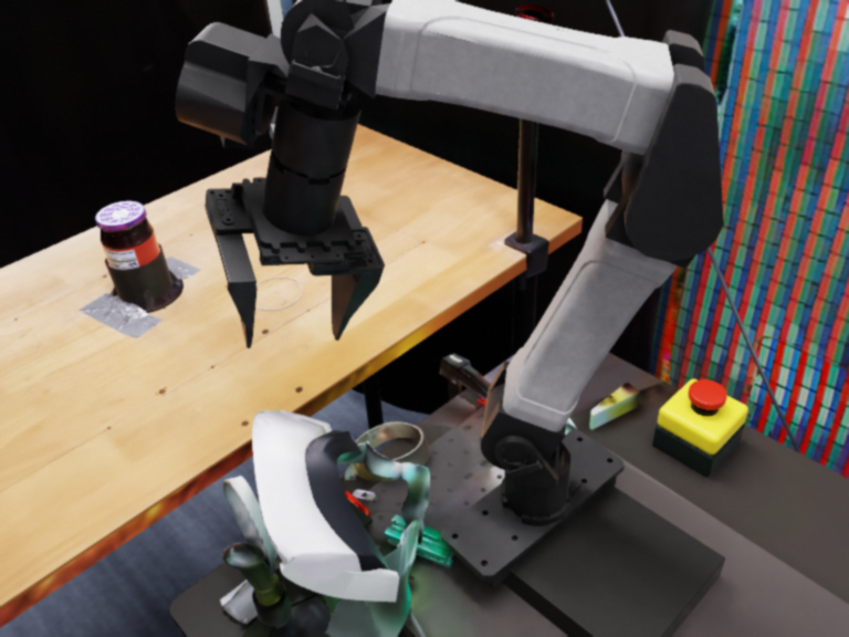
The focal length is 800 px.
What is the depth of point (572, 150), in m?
1.40
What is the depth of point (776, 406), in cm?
92.3
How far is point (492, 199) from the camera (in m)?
1.34
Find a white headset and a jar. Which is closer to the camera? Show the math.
White headset: at (300, 480), depth ≈ 62.4 cm
Jar: at (134, 244), depth ≈ 108.8 cm
Compare the depths: 62.4 < 108.8
Closer to the camera: white headset
